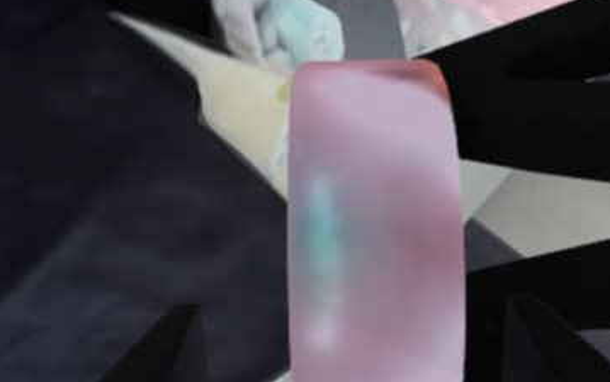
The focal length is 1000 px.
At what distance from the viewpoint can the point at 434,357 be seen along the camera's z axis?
0.336 feet

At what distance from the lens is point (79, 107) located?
0.900 ft

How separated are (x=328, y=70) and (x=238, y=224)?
19.7cm

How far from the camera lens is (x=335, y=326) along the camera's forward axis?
102 millimetres

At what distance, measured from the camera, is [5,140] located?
26.9cm

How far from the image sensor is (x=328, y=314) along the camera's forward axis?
10.1 cm

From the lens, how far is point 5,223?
0.276 metres

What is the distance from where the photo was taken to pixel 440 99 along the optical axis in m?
0.108

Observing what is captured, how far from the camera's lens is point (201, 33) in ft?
1.059

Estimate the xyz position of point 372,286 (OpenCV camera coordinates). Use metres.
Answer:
(0.007, 0.009, 0.101)

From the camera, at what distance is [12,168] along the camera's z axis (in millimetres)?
270

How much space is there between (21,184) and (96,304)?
0.053 m

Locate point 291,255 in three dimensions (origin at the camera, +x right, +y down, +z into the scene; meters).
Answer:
(-0.001, 0.006, 0.102)

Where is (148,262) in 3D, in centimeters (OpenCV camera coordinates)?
(-4.6, 2.1, 30.2)
